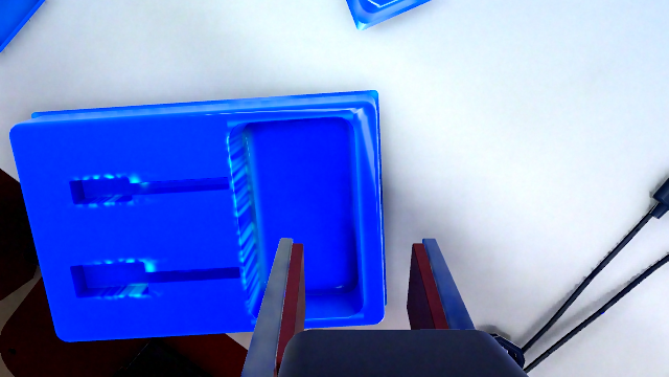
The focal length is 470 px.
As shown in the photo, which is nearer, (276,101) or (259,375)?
(259,375)

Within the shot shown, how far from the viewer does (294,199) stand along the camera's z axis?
0.209 meters

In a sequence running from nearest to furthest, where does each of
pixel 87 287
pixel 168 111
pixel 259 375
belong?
1. pixel 259 375
2. pixel 168 111
3. pixel 87 287

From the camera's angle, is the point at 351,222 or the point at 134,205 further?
the point at 351,222

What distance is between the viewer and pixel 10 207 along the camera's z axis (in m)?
0.831

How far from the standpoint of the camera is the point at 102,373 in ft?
2.432

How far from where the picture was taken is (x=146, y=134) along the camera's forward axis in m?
0.180

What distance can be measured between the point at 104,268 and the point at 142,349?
0.600 m

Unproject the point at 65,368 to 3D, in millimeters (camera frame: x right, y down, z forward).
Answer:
(-422, 281, 739)

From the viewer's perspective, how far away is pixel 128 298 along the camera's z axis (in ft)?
0.649

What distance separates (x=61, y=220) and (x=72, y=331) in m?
0.050

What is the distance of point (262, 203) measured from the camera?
0.209 m

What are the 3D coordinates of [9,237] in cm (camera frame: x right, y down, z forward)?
(-60.2, 9.0, 87.3)

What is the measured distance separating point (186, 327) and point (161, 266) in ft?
0.095

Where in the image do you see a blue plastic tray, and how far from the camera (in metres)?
(221, 197), 0.187 metres

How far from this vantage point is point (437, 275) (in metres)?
0.115

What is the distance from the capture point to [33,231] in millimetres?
190

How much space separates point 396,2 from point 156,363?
27.89 inches

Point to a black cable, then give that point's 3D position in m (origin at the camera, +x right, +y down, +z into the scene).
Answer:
(660,207), at (0.142, 0.008, 0.205)
